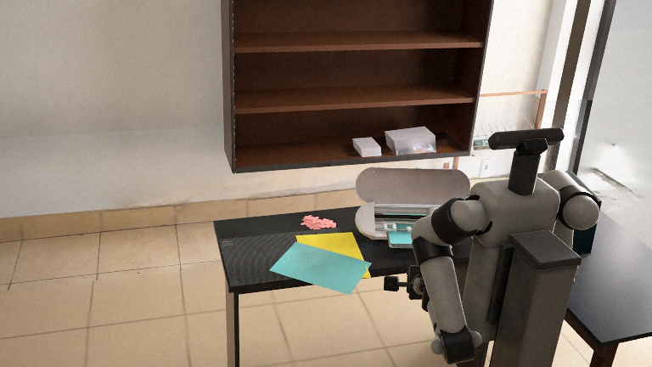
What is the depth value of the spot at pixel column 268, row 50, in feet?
10.7 feet
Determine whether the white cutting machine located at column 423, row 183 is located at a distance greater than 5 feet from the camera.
Yes
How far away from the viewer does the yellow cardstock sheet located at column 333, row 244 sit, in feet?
7.8 feet
